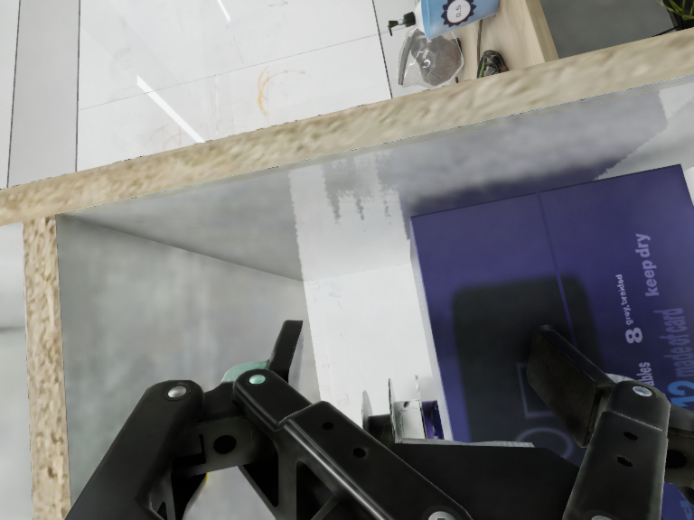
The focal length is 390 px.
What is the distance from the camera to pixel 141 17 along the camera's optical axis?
161.0 cm

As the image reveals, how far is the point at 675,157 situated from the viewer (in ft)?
0.57

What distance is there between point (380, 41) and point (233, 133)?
2.027ft

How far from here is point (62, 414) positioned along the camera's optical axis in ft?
0.38

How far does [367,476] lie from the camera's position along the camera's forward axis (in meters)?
0.07

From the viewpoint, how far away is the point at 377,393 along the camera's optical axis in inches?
45.09

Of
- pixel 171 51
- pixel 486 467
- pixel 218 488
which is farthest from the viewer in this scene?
pixel 171 51

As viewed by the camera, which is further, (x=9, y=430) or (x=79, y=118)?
(x=79, y=118)

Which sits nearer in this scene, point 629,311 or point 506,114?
point 506,114

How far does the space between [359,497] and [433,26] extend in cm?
84.8

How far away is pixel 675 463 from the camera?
3.88 inches

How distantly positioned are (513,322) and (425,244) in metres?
0.05

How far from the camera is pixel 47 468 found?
0.373 ft

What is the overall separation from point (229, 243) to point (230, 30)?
163.4 centimetres

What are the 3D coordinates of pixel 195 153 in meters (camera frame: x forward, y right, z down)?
(0.119, -0.046, -0.032)

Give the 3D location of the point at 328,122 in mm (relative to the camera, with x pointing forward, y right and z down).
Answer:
(114, -5, -40)

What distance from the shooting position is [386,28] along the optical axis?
4.619ft

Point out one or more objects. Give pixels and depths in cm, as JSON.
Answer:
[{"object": "filament spool", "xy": [407, 426], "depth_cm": 87.2}]
